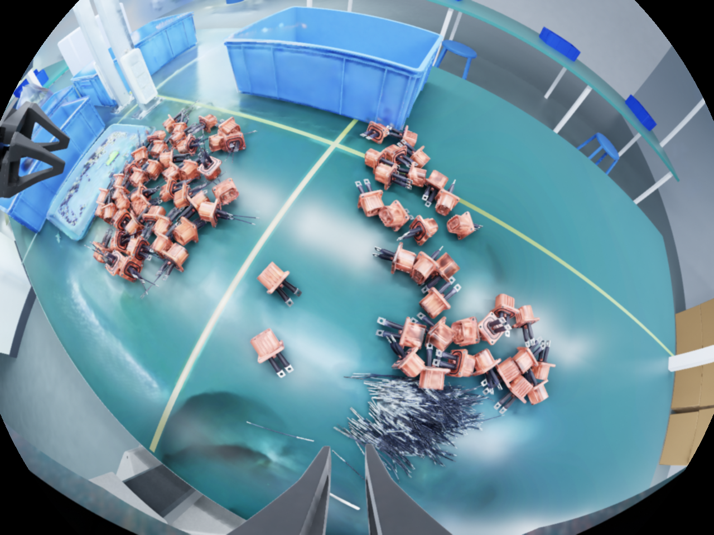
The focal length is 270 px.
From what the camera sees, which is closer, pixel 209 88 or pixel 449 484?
pixel 449 484

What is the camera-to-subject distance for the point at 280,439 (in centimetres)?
29.6

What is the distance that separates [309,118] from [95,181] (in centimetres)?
56.4

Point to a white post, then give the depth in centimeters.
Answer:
(125, 98), 50.1 centimeters

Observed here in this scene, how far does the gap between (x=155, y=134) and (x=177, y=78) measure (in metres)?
0.362

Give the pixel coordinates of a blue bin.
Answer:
(366, 73)

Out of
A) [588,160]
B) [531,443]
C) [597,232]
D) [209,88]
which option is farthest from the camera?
[588,160]

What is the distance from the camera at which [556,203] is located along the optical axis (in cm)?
51.5

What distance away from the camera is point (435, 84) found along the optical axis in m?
0.634

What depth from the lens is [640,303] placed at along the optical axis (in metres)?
0.452

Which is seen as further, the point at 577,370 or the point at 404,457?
the point at 577,370

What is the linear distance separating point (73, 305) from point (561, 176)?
1.211m

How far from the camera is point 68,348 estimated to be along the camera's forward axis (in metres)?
0.274

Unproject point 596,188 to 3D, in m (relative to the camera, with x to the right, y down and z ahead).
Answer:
(0.772, -0.257, 0.585)

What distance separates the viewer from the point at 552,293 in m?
0.422

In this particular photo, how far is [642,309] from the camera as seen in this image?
446 millimetres

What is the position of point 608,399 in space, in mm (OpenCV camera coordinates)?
(562, 295, 348)

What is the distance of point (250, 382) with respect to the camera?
32.0 cm

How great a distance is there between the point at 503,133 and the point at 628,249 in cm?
54.6

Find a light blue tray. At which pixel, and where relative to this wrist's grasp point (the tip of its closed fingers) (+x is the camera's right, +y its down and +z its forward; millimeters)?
[98,175], offset (-640, -319, 302)

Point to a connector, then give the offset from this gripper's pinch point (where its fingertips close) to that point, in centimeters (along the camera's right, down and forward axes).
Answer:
[466,224], offset (18.2, -16.1, 29.7)
